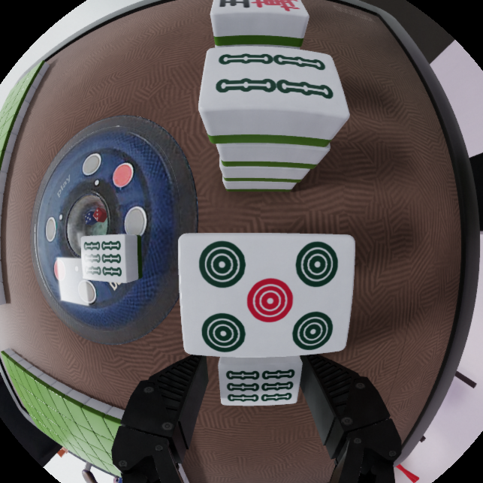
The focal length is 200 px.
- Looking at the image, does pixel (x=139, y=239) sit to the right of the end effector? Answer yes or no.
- no
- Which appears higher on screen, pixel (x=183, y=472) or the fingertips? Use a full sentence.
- The fingertips are higher in the 2D image.
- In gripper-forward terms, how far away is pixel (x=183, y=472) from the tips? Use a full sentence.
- The axial distance from the jaws to pixel (x=183, y=472) is 0.7 inches.
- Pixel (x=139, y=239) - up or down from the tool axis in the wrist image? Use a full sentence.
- Judging by the wrist camera, the tool tip reaches alignment with pixel (x=139, y=239) by moving up.
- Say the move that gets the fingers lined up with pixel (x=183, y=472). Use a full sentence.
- In the plane normal to the approach direction, the tool must move to align with pixel (x=183, y=472) by 3.7 inches left and 9.4 inches down.
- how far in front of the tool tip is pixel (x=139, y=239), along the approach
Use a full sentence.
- Moving straight along its axis, the tool tip reaches the level of pixel (x=139, y=239) after 0.7 inches.
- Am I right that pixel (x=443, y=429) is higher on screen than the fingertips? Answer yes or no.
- No.
